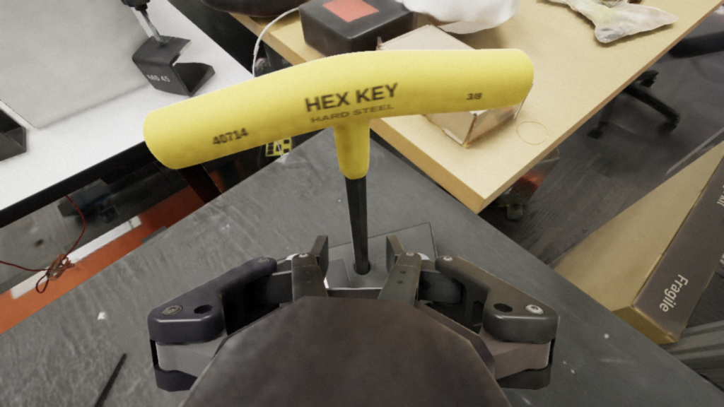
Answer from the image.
Depth comparison of the spot at <467, 117> and the spot at <711, 170>: the farther is the spot at <711, 170>.
The spot at <397, 27> has a depth from the camera of 39 centimetres.
Checking the spot at <347, 71> against the spot at <119, 266>, the farther from the camera turns out to be the spot at <119, 266>.
The estimated distance from the spot at <119, 266> to the spot at <415, 279> is 30 centimetres.
